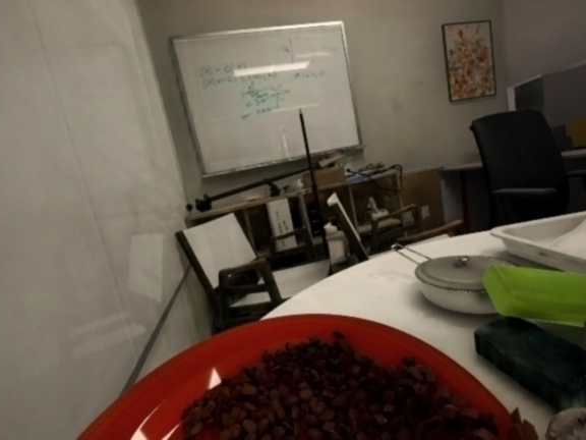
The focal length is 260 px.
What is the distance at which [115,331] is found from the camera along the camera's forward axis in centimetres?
50.1

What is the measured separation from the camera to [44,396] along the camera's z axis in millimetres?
310

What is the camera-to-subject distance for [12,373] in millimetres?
277

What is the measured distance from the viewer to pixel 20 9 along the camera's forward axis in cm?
43.7

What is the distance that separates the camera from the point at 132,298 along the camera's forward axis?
1.996ft

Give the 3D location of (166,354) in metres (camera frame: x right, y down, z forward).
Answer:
(-0.378, 0.400, 0.758)

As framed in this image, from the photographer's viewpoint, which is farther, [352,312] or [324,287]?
[324,287]

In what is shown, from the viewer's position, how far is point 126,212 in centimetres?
69.1

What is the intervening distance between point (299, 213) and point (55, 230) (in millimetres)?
1340

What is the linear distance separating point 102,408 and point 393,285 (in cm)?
49.7

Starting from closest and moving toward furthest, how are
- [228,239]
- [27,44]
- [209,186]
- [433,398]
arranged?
[433,398] < [27,44] < [228,239] < [209,186]

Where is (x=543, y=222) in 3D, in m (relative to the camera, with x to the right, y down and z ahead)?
(0.357, 0.004, 0.385)

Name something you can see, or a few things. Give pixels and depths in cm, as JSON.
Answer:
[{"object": "office chair", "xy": [533, 177], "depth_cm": 141.0}]

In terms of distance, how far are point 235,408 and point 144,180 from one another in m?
0.927

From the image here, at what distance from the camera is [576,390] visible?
14.8cm

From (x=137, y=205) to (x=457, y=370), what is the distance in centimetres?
86.6

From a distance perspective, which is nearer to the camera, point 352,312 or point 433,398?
point 433,398

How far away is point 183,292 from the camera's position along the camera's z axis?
3.691 ft
